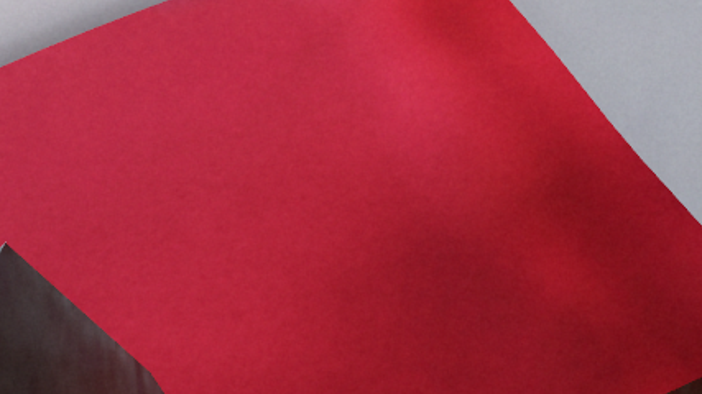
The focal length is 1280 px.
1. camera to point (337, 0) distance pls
Roughly 19.7cm.
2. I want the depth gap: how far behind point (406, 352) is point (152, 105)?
Roughly 3.7cm.
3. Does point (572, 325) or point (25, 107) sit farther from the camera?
Point (25, 107).
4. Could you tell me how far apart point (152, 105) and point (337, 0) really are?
Roughly 3.3cm.
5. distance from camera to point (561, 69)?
Roughly 17.2cm.
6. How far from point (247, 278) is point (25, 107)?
Roughly 5.0cm.
